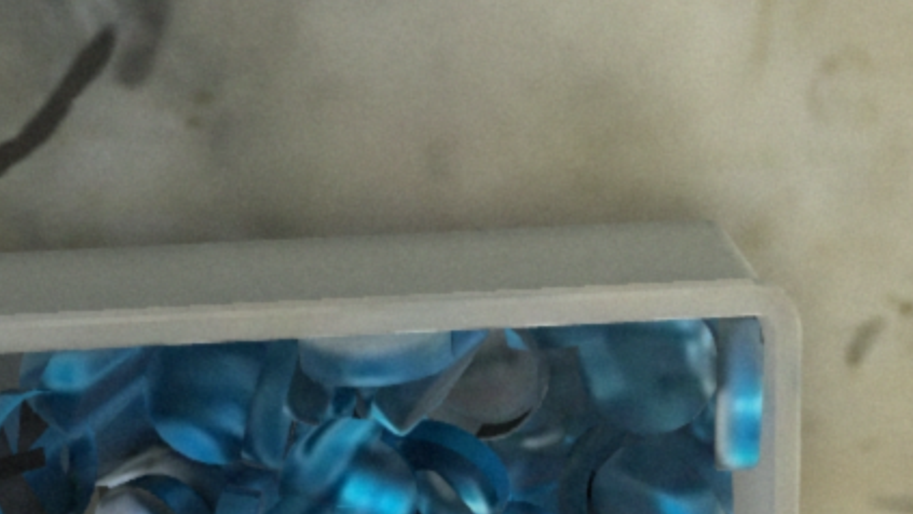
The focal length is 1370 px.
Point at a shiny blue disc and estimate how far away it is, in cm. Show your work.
Position in the image: (480, 487)
Opposite edges: (416, 425), (504, 507)
Apparent span = sqrt((504 - 416)**2 + (507 - 425)**2) = 120 px
Physical span ~ 1.4 cm
Depth = focal length * physical span / apparent span = 1370 * 1.4 / 120 = 16.0 cm
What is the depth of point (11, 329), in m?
0.130
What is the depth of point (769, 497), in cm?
14.0
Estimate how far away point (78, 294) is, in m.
0.145
